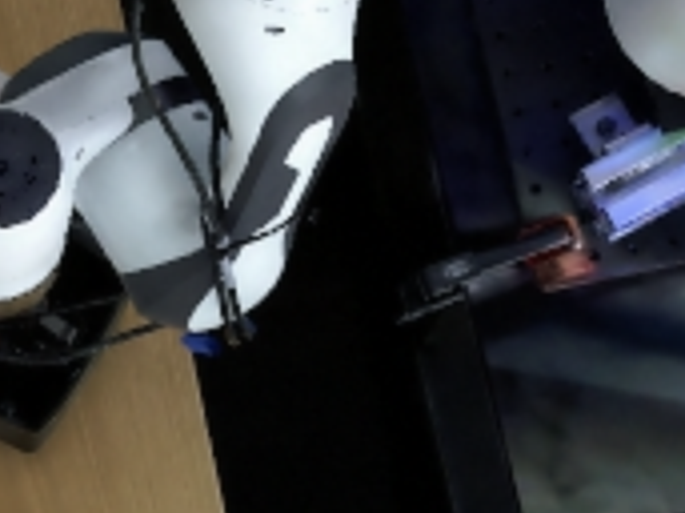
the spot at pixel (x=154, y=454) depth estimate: 4.0 m
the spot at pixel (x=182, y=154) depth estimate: 3.6 m
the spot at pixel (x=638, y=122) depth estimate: 4.1 m
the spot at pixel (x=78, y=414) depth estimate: 4.0 m
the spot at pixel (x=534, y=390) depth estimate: 4.0 m
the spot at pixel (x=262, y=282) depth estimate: 3.7 m
